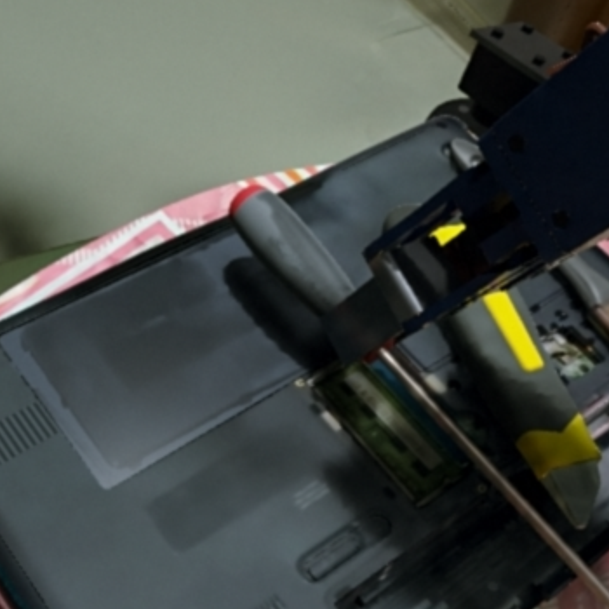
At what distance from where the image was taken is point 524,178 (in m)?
0.242

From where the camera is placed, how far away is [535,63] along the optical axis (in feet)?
0.873

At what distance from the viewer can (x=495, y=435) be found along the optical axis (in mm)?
375

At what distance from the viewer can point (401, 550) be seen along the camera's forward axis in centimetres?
33.1

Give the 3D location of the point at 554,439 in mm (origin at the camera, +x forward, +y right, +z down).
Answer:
(359, 101, 56)

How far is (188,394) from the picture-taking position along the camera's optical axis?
0.357 meters

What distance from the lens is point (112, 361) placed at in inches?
14.16

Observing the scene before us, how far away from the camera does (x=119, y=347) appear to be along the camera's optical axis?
365 millimetres

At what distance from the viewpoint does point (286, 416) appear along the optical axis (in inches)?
14.14

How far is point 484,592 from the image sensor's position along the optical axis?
13.59 inches
